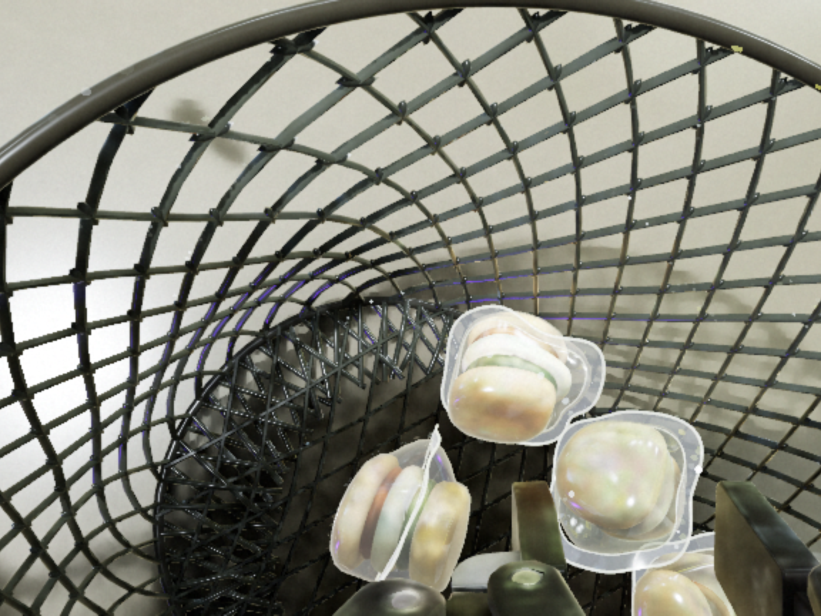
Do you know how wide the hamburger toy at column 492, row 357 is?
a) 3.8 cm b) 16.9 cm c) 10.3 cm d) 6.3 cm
a
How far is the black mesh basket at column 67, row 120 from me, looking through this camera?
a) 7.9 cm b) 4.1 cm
a
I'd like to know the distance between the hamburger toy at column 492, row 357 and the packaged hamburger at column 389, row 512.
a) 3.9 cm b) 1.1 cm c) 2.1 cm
a
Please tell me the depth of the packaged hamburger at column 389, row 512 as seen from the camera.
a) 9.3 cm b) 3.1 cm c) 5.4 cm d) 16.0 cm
d
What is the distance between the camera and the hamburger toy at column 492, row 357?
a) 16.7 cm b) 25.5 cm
a
